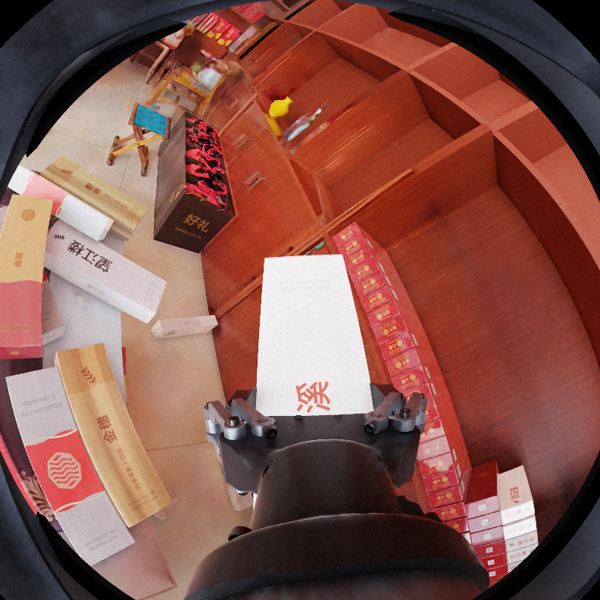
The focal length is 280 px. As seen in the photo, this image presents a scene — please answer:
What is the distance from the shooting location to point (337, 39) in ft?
3.841

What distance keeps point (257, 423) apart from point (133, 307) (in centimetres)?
46.6

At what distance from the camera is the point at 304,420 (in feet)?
0.419

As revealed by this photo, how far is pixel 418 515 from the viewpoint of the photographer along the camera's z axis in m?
0.051

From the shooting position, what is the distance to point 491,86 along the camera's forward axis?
33.46 inches

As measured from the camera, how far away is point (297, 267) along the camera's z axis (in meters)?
0.299

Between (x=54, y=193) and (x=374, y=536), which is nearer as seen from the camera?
(x=374, y=536)

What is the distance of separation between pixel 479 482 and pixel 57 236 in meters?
1.178

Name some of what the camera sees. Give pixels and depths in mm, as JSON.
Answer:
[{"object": "black gift container", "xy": [191, 177], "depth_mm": 1135}, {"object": "red carton", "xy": [397, 343], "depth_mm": 696}]

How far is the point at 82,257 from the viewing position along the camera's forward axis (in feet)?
1.305

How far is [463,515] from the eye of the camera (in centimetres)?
46.0

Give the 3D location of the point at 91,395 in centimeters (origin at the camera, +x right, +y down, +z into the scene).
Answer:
(-31.2, 13.7, 31.0)

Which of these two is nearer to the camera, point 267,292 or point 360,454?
point 360,454

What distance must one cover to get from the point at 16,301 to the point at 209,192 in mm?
1049

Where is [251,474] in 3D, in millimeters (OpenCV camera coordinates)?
(-19, 68, 92)

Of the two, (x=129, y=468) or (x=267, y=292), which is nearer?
(x=267, y=292)

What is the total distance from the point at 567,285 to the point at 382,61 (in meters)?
1.237

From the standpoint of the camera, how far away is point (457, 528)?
0.453 metres
